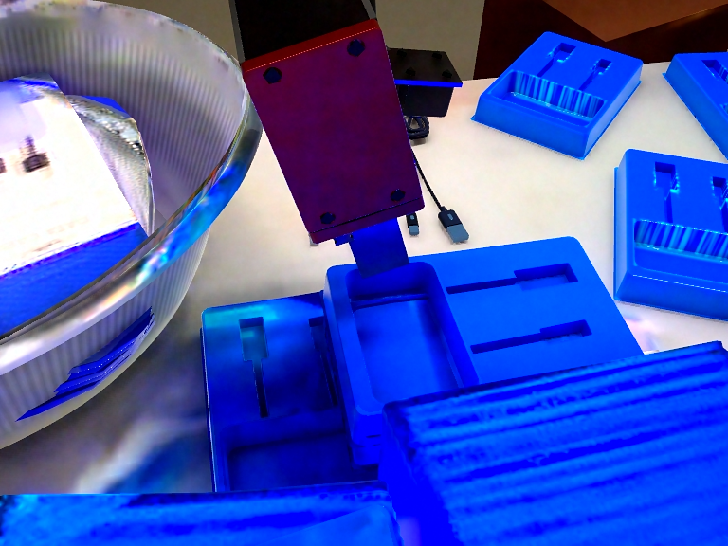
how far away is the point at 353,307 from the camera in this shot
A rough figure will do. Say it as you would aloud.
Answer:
forty centimetres
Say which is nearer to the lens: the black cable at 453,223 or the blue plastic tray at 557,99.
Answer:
the black cable
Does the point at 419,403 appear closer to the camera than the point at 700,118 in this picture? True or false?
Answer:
true
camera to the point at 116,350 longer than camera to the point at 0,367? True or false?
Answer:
true
